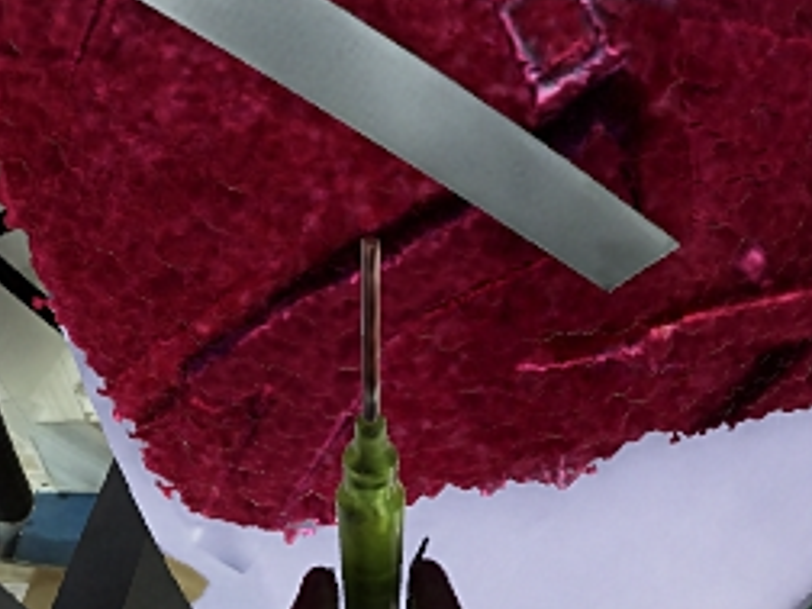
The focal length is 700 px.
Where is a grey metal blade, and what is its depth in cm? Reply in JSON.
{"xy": [388, 78], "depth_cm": 11.0}
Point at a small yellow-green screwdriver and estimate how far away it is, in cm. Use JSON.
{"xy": [385, 507], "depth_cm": 8.1}
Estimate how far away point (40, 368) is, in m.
1.251
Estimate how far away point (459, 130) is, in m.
0.113
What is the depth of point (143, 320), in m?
0.135
